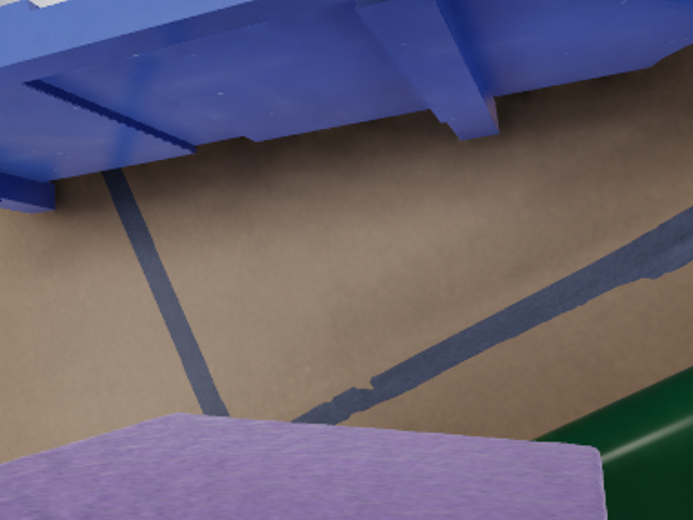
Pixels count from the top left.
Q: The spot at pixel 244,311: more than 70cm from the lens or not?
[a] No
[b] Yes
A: a
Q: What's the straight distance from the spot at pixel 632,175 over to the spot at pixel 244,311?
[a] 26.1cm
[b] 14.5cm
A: b
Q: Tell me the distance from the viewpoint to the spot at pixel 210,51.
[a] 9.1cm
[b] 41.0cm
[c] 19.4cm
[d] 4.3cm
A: c
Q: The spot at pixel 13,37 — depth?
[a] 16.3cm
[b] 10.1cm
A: a
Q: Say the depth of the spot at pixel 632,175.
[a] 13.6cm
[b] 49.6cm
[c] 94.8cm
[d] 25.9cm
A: d
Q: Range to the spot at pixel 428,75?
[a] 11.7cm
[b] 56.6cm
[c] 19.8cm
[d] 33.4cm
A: c
